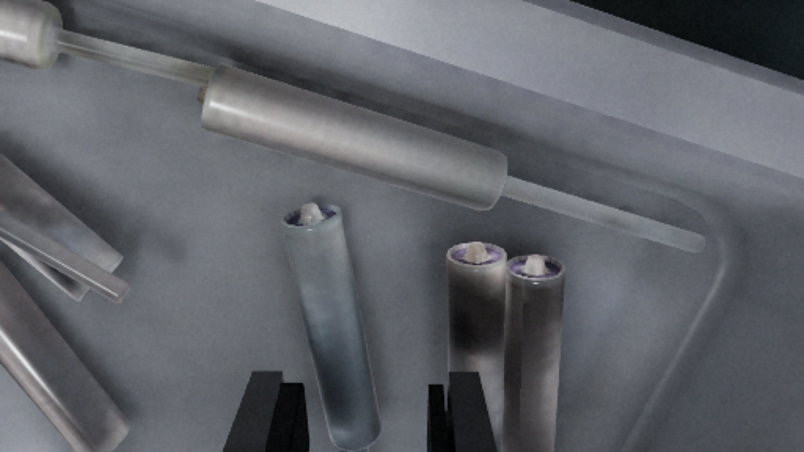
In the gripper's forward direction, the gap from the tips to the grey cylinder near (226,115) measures 2.5 centimetres.
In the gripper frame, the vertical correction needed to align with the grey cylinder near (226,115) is 3.4 centimetres up.
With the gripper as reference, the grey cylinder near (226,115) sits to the left.
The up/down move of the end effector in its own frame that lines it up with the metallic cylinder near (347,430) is 2.7 centimetres down.
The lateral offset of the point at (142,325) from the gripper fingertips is 4.6 centimetres to the left.
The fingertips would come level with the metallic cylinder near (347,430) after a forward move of 2.1 centimetres.
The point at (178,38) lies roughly 6.6 centimetres from the fingertips.
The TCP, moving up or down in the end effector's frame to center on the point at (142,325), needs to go 1.2 centimetres down.
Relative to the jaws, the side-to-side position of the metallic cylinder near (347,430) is 0.5 centimetres to the left.
